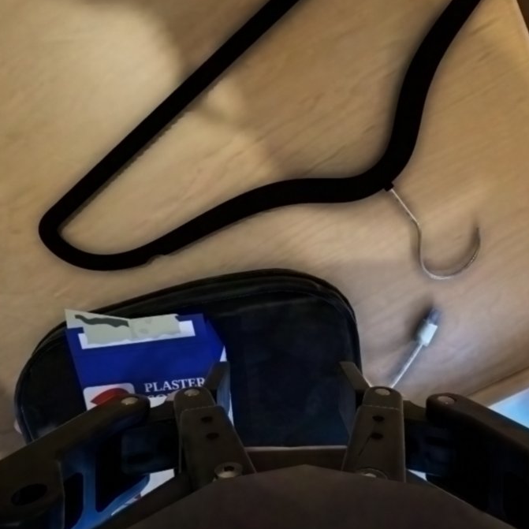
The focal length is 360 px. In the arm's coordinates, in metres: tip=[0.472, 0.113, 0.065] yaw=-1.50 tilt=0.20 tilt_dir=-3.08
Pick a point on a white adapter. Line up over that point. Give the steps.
White adapter: pixel (429, 331)
Where the gripper would land: (279, 327)
Gap right in the image ≈ 0.116 m
Gap up in the image ≈ -0.023 m
Image right, in the arm's axes = (cos(yaw), sin(yaw)) = (cos(-1.50), sin(-1.50)) = (0.071, -0.997)
Image up, in the arm's axes = (-sin(yaw), cos(yaw)) = (0.997, 0.071)
Move = gap right × image right + gap up × image up = 0.116 × (0.071, -0.997) + (-0.023) × (0.997, 0.071) = (-0.015, -0.117) m
New position = tip + move = (0.472, 0.113) + (-0.015, -0.117) = (0.457, -0.004) m
Length of the move = √((-0.015)² + (-0.117)²) = 0.118 m
Lined up before the move (within 0.02 m)? 0.118 ≥ 0.02, so no
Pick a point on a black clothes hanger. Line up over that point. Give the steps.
Black clothes hanger: pixel (156, 118)
Where the gripper would land: (279, 327)
Gap right in the image ≈ -0.084 m
Gap up in the image ≈ 0.132 m
Image right, in the arm's axes = (cos(yaw), sin(yaw)) = (cos(-1.50), sin(-1.50)) = (0.071, -0.997)
Image up, in the arm's axes = (-sin(yaw), cos(yaw)) = (0.997, 0.071)
Move = gap right × image right + gap up × image up = -0.084 × (0.071, -0.997) + 0.132 × (0.997, 0.071) = (0.126, 0.093) m
New position = tip + move = (0.472, 0.113) + (0.126, 0.093) = (0.598, 0.206) m
Length of the move = √(0.126² + 0.093²) = 0.157 m
Lined up before the move (within 0.02 m)? 0.157 ≥ 0.02, so no
